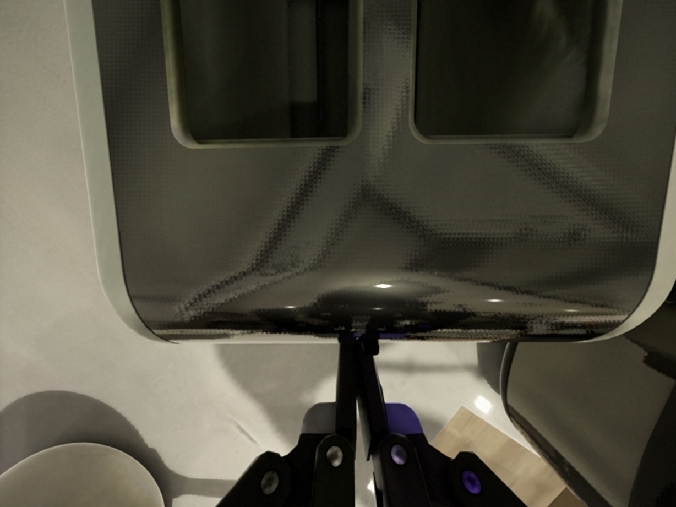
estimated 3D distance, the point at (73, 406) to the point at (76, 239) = 20.4 centimetres
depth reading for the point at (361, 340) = 6.8 centimetres
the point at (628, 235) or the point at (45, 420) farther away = The point at (45, 420)
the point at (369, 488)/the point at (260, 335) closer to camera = The point at (260, 335)
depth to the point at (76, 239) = 24.7 centimetres
